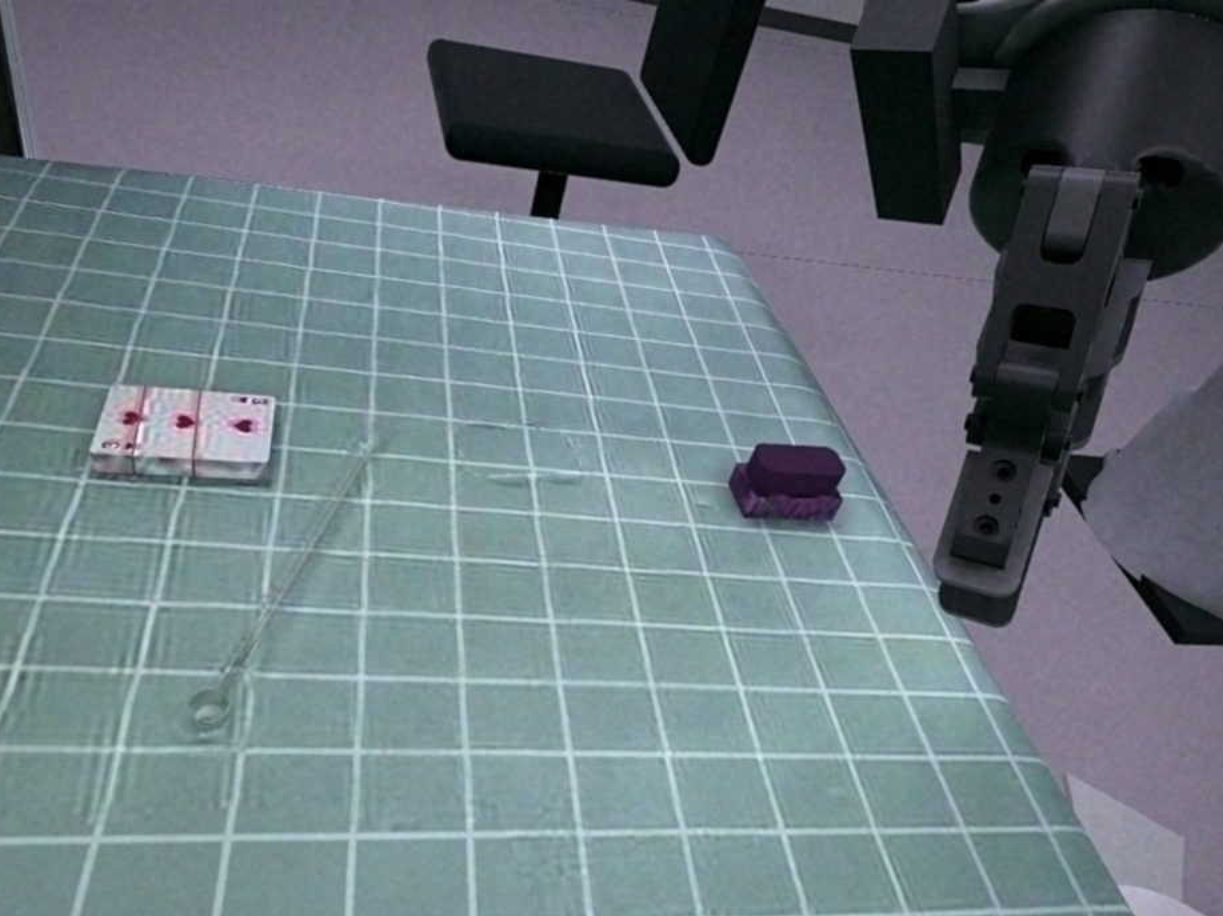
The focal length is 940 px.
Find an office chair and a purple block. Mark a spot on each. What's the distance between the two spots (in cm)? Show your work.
Office chair: at (559, 128), depth ≈ 154.4 cm
Purple block: at (795, 478), depth ≈ 56.5 cm
Difference in the image plane ≈ 63.3 cm
Depth difference = 154.4 - 56.5 = 97.9 cm
Total distance = √(difference in the image plane² + depth difference²) = √(63.3² + 97.9²) = 116.6 cm
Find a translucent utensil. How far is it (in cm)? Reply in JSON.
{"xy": [207, 707], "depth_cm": 40.5}
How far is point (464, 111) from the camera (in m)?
1.507
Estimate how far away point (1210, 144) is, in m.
0.257
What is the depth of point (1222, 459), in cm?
57.4
